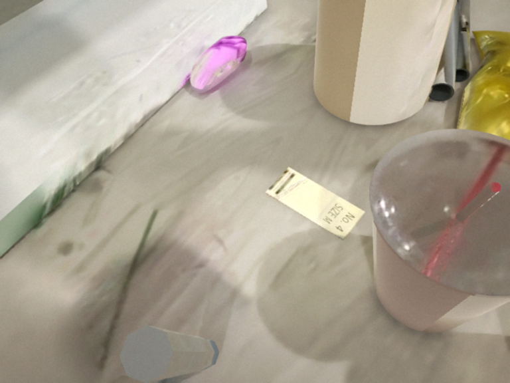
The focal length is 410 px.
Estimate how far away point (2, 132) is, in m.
0.47
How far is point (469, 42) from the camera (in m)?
0.49
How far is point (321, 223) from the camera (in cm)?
39.9
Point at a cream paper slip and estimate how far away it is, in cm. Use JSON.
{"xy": [322, 211], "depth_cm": 40.6}
